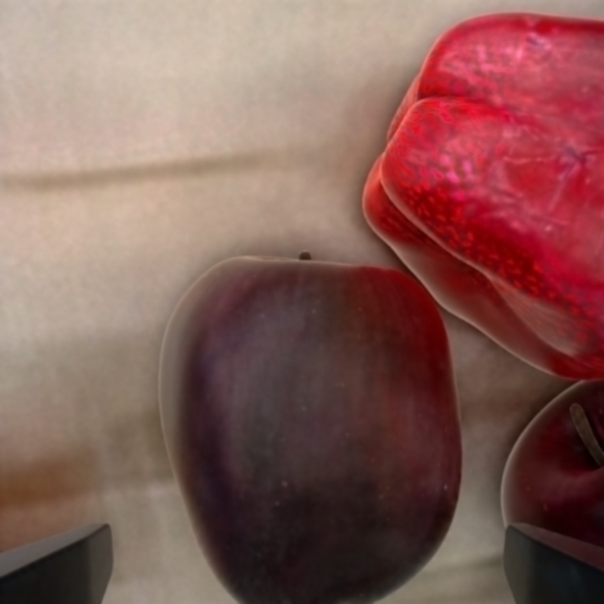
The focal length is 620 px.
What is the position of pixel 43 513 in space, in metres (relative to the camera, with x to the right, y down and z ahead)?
(-0.070, 0.057, 0.168)

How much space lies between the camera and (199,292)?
0.401ft

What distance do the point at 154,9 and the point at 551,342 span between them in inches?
4.71

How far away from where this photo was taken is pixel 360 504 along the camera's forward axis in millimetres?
106

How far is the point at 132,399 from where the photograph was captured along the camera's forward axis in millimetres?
165

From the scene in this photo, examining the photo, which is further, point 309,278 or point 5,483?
point 5,483

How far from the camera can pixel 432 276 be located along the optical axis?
0.494 feet

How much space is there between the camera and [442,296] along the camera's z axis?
15.5 centimetres

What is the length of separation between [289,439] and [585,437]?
3.46 inches

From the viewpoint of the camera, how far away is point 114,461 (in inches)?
6.61

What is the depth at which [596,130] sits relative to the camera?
0.359ft

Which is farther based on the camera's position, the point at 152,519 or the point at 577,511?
the point at 152,519

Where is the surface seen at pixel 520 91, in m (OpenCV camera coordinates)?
(0.040, -0.039, 0.114)

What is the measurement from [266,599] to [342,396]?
0.040 metres

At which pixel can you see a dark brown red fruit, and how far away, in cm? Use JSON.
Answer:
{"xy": [336, 494], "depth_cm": 10.4}

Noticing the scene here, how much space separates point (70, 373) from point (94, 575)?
0.200ft

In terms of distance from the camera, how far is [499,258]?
0.386ft

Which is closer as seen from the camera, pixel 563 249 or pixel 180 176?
pixel 563 249
